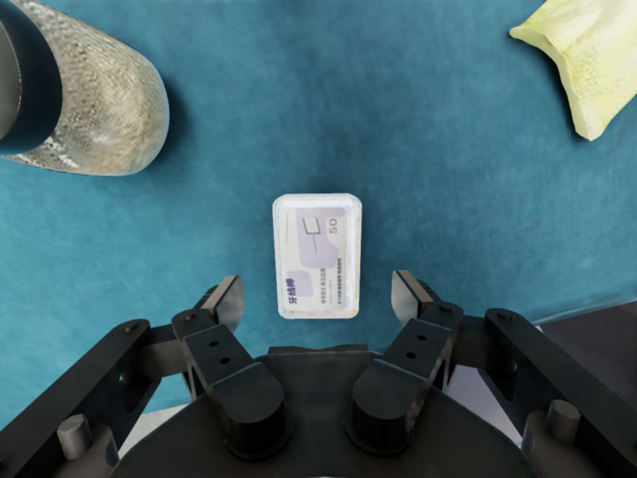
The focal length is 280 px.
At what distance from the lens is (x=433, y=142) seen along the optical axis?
0.199 meters

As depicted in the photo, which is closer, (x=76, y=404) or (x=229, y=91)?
(x=76, y=404)

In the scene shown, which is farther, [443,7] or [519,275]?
[519,275]

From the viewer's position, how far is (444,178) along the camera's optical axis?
0.205 m

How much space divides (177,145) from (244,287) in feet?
0.391

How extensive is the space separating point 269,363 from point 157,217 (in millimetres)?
182

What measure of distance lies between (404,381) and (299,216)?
0.133 m

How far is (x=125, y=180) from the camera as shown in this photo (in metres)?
0.206

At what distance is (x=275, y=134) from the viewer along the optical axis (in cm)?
19.7

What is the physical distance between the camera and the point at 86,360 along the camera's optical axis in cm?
8.1

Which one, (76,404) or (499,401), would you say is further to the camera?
(499,401)

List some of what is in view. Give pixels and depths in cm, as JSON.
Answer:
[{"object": "spice jar", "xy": [113, 78], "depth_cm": 13.0}, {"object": "plastic box", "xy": [313, 249], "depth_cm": 18.7}]

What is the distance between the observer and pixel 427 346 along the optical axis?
0.247 ft

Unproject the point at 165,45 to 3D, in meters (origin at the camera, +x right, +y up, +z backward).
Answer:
(-0.100, 0.127, -0.182)

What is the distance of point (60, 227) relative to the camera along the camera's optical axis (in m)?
0.216

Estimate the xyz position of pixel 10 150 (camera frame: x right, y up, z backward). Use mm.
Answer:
(-129, 37, -116)

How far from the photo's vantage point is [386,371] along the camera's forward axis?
0.063m

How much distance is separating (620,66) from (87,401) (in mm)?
290
